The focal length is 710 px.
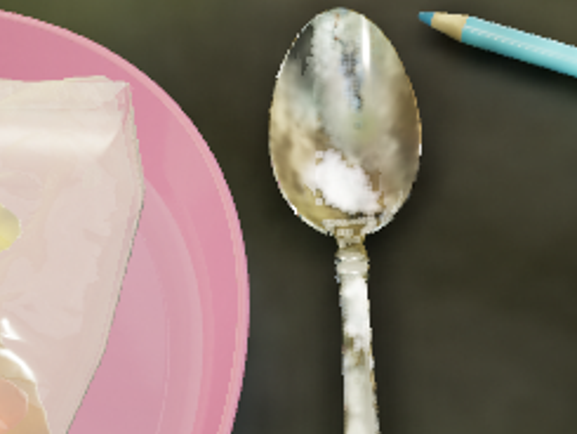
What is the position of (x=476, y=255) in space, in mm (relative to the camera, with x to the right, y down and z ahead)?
(42, 9, 153)

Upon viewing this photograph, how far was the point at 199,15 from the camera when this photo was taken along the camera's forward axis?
212 mm

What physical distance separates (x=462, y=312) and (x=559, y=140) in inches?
2.22

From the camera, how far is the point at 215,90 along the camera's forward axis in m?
0.192

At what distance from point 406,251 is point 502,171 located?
3.3 centimetres

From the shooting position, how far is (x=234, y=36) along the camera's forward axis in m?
0.205

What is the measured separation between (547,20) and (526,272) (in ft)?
0.287

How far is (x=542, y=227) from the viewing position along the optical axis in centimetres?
15.6

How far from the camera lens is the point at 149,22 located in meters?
0.212

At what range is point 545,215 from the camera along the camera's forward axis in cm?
15.8

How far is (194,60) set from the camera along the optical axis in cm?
20.0

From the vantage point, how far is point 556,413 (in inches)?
5.08

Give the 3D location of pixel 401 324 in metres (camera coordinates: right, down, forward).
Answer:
(0.024, 0.022, 0.144)
